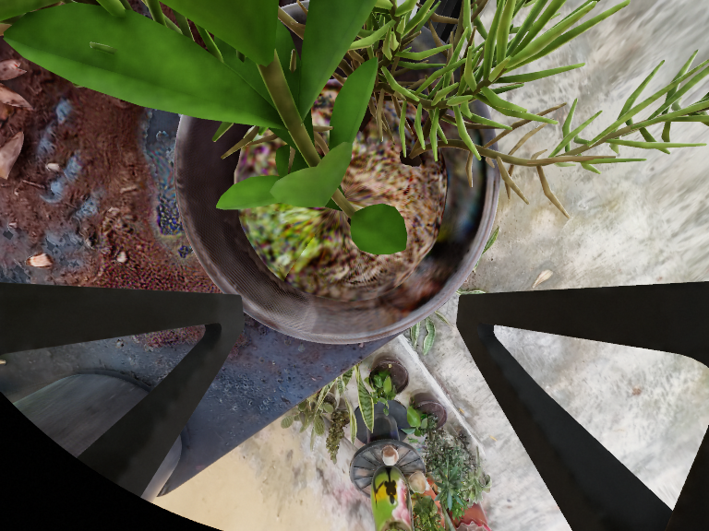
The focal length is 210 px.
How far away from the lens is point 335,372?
0.263 meters

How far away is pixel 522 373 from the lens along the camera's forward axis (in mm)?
61

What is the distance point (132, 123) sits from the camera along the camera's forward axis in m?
0.202

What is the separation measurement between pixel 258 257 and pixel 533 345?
1425 millimetres

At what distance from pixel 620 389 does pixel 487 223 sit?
1850 mm

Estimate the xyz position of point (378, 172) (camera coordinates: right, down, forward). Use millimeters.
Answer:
(14, -57, 127)

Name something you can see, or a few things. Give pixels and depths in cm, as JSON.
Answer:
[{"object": "brown dry leaf", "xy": [15, 145], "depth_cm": 20.4}, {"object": "green plant stem", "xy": [651, 143], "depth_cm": 7.6}, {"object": "grey-green potted plant", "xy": [447, 459], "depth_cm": 86.6}, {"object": "snake plant", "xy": [366, 398], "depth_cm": 66.8}, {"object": "broad leaved plant", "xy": [186, 69], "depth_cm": 4.0}, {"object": "potted seedling", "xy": [421, 412], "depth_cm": 94.2}]

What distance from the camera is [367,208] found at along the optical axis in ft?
0.276

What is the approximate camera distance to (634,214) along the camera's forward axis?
3.030 feet

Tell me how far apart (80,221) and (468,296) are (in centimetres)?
37.0

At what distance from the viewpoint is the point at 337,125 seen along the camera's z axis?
7.2cm

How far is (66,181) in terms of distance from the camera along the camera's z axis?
0.214 meters

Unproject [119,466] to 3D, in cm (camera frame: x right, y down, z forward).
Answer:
(-5.0, 4.3, 4.4)

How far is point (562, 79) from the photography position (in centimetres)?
79.6

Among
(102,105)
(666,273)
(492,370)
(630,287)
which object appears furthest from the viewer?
(666,273)

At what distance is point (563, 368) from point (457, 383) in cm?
56.2

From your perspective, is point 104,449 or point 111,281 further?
point 111,281

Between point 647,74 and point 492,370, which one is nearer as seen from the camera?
point 492,370
